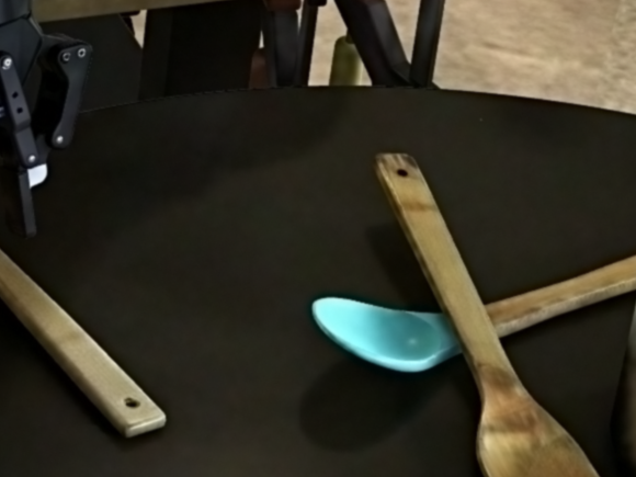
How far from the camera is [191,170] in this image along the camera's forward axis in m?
1.525

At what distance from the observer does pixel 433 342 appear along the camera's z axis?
1.407 m

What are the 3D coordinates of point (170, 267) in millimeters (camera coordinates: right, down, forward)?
(-80, 16, 1451)

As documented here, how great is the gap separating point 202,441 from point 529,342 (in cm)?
20.3

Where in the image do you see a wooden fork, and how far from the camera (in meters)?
[92, 370], 1.360 meters

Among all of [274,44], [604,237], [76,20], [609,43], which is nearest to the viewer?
[604,237]

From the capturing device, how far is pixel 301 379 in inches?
54.66

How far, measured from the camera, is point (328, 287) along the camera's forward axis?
1454 millimetres

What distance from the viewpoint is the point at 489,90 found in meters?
3.024

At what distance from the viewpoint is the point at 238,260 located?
1463mm

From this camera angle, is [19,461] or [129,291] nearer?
[19,461]

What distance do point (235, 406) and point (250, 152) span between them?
227mm

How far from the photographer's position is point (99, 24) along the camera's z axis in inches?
106.54

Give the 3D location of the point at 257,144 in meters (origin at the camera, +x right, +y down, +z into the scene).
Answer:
(-0.036, -0.055, 1.555)

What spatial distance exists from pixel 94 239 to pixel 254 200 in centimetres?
10.2

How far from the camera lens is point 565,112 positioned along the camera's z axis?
1.623 metres

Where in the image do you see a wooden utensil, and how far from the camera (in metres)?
[517, 473], 1.336 metres

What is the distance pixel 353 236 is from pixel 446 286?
87 millimetres

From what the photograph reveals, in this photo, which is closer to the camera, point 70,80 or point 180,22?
point 70,80
